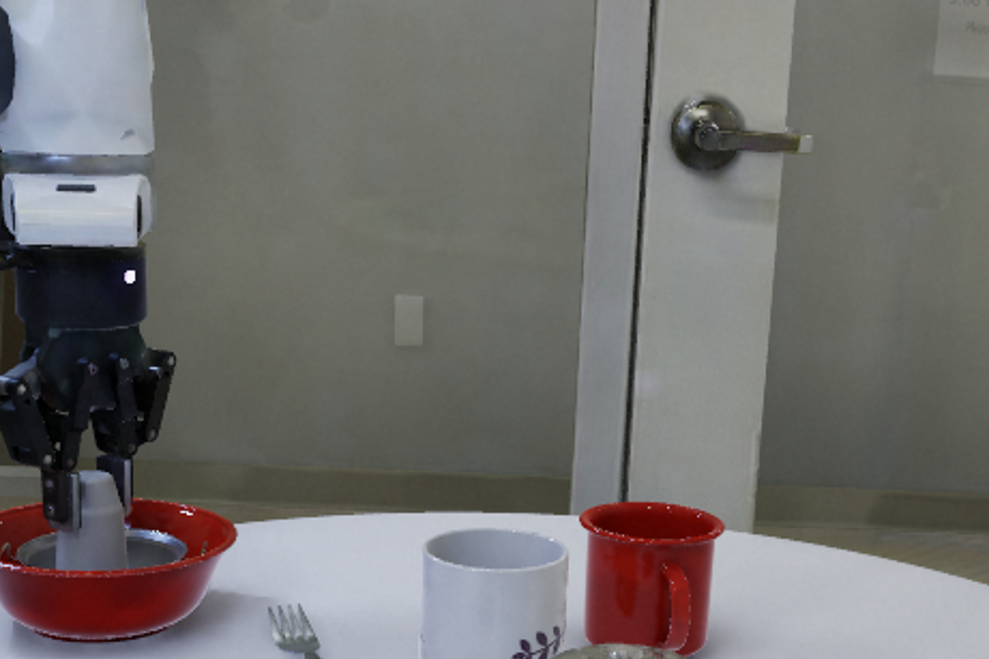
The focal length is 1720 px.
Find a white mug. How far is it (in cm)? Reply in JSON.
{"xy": [477, 617], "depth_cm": 92.0}
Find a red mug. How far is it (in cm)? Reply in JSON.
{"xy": [646, 546], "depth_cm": 104.7}
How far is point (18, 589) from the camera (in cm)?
100.9
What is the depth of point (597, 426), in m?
2.206
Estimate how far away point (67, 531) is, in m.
1.041
